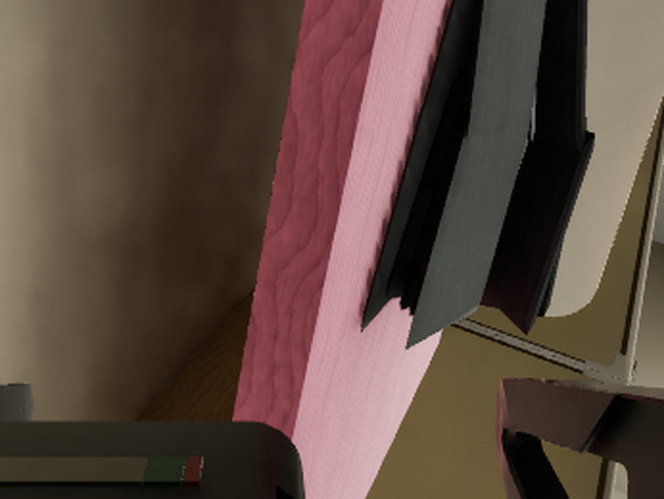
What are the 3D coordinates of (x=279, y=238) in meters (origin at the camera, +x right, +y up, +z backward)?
(-0.015, 0.003, -0.267)

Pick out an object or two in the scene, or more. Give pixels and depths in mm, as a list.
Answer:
- folded dark garment [513,152]: 369 mm

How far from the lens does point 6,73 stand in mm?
273

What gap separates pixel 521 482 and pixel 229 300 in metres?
0.39

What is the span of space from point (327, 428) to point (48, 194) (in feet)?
0.42

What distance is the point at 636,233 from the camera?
1250 mm

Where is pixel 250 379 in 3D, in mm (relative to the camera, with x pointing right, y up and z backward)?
(-25, -38, -292)

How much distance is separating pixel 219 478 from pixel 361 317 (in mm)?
251

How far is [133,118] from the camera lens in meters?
0.36

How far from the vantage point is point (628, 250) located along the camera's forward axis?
121.3cm

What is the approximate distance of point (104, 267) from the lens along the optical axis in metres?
0.38

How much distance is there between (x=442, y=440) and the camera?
897mm

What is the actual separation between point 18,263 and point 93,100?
6.2 centimetres

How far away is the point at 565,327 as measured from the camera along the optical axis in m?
1.06

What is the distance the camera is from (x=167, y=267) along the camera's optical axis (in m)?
0.45
